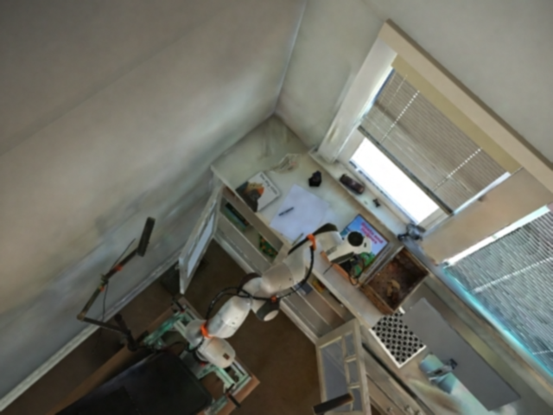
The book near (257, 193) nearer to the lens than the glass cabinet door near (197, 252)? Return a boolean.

True

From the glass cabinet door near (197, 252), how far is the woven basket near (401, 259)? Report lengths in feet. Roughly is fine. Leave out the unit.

4

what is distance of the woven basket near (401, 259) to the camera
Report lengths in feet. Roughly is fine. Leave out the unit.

9

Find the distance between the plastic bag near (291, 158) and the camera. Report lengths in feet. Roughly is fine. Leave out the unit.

9

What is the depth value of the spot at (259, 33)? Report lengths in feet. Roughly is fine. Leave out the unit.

7

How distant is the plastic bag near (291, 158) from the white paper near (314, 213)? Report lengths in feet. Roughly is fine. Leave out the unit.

1

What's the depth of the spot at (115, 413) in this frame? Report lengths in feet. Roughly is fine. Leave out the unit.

8

